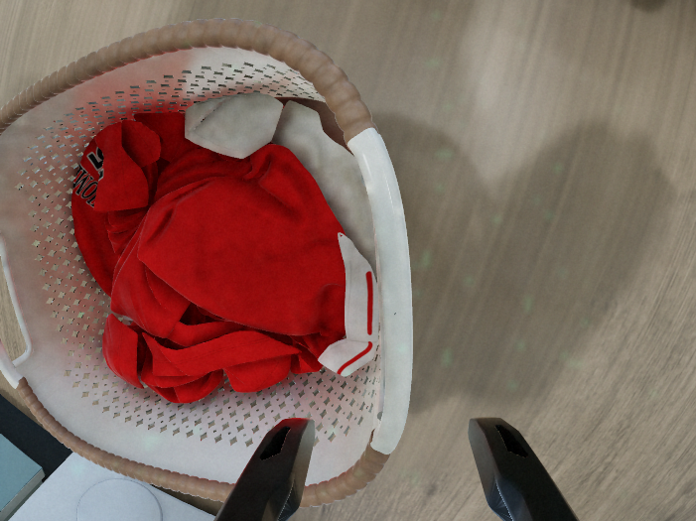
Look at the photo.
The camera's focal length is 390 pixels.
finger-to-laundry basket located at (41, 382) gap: 11 in.
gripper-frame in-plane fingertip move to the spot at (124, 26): Left: 9 in, up: 9 in.
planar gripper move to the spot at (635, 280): Right: 8 in, up: 0 in.
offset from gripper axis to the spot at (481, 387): Right: 3 in, down: 3 in.
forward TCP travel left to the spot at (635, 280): 7 in.
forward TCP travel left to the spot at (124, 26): 7 in.
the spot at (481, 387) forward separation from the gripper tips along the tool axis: 8 in.
